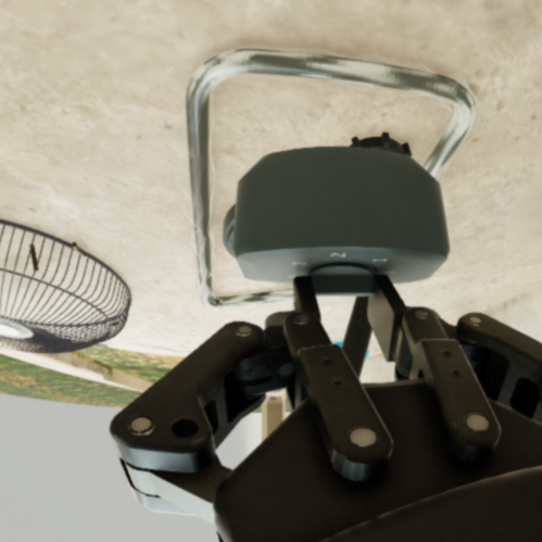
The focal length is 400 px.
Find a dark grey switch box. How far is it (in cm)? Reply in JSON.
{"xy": [347, 204], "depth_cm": 14.9}
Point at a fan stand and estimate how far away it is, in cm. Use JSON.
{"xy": [183, 115], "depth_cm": 19.9}
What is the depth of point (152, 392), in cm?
9.0
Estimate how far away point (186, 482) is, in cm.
7.4
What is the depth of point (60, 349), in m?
0.43
